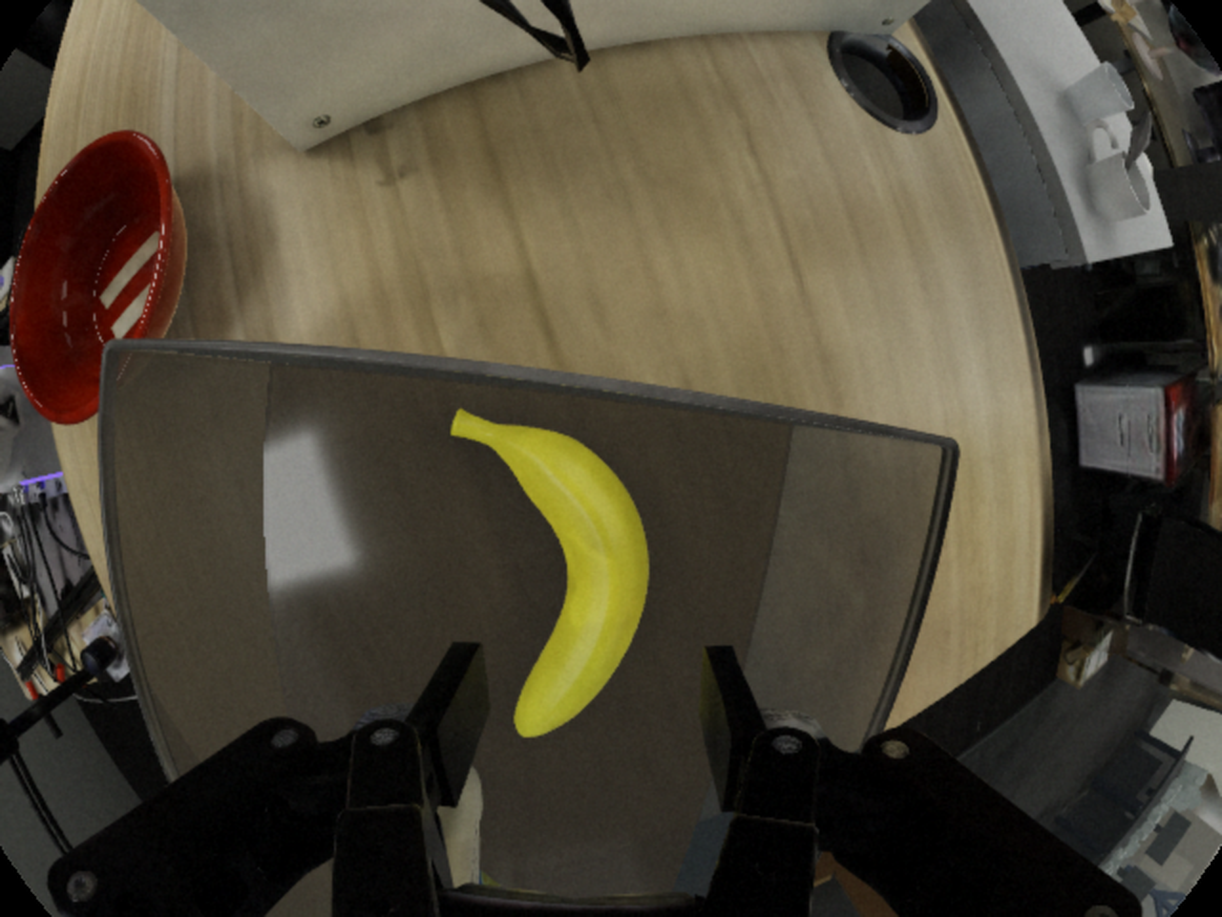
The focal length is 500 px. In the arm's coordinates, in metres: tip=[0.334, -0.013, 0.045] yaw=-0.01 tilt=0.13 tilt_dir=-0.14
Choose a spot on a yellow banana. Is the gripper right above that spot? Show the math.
Yellow banana: at (602, 564)
Spot straight below the gripper: (571, 554)
Error right in the picture ≈ 0.013 m
Error up in the picture ≈ -0.003 m
Picture right, in the arm's axes = (cos(yaw), sin(yaw)) = (cos(-0.01), sin(-0.01)) = (1.000, -0.010)
Picture up, in the arm's axes = (-sin(yaw), cos(yaw)) = (0.010, 1.000)
Move = error right * picture right + error up * picture up = 0.013 * (1.000, -0.010) + (-0.003) * (0.010, 1.000) = (0.013, -0.003) m
New position = tip + move = (0.334, -0.013) + (0.013, -0.003) = (0.347, -0.016) m
Length of the move = sqrt(0.013^2 + (-0.003)^2) = 0.013 m
Lined up (within 0.02 m)? 0.013 < 0.02, so yes
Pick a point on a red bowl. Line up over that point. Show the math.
Red bowl: at (111, 193)
Spot straight below the gripper: (571, 554)
Error right in the picture ≈ -0.283 m
Error up in the picture ≈ 0.205 m
Picture right, in the arm's axes = (cos(yaw), sin(yaw)) = (cos(-0.01), sin(-0.01)) = (1.000, -0.010)
Picture up, in the arm's axes = (-sin(yaw), cos(yaw)) = (0.010, 1.000)
Move = error right * picture right + error up * picture up = -0.283 * (1.000, -0.010) + 0.205 * (0.010, 1.000) = (-0.281, 0.208) m
New position = tip + move = (0.334, -0.013) + (-0.281, 0.208) = (0.053, 0.195) m
Length of the move = sqrt((-0.281)^2 + 0.208^2) = 0.350 m
Lined up already (within 0.02 m)? 0.350 >= 0.02, so no
